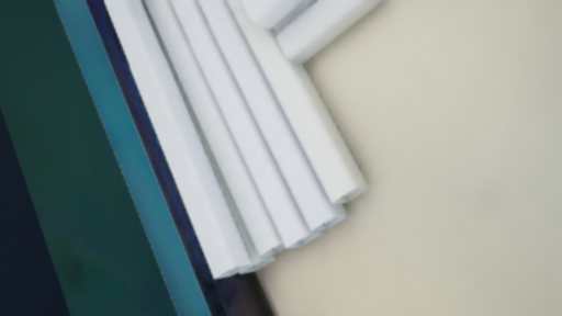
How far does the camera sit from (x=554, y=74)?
307mm

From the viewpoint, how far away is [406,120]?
34.7cm

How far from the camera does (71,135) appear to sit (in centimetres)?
63.5

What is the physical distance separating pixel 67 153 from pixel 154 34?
264 millimetres

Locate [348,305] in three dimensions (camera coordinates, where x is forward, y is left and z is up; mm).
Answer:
(363, -37, -81)

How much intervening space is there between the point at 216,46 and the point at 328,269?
0.147m

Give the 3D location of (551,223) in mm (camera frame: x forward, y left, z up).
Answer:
(306, -125, -30)

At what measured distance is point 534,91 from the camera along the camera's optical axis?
312mm

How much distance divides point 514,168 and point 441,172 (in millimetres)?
36

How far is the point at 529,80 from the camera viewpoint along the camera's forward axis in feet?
1.027

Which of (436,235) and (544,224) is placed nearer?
(544,224)

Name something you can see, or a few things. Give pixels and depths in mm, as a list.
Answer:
- long white bar (266, 232): 371 mm

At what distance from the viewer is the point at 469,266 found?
32.7 cm

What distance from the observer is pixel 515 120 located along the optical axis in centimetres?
31.6

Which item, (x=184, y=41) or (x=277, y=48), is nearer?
(x=277, y=48)

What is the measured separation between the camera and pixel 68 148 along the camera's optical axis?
0.637 m

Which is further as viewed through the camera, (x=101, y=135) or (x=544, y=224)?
(x=101, y=135)

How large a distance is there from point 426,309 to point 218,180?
0.139 meters
